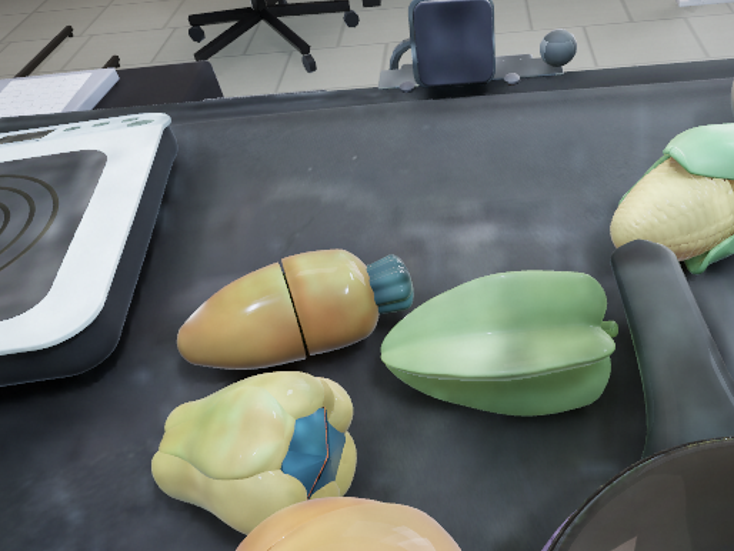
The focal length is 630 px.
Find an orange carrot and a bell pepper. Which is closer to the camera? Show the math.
Orange carrot: pixel (337, 300), depth ≈ 21.4 cm
Bell pepper: pixel (310, 453), depth ≈ 16.6 cm
Compare the depths: 16.6 < 21.4
Closer to the camera: bell pepper
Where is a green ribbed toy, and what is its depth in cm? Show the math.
Position in the image: (530, 329)
Opposite edges: (383, 343), (615, 343)
Size in pixels = 615 - 383 = 232 px
Physical size ≈ 7.5 cm
Distance from the camera = focal length * physical size / size in pixels = 630 * 7.5 / 232 = 20.4 cm
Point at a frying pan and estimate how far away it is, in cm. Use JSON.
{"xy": [654, 291], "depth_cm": 20.5}
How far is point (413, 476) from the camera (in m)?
0.201
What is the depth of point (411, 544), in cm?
12.8
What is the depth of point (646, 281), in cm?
20.8
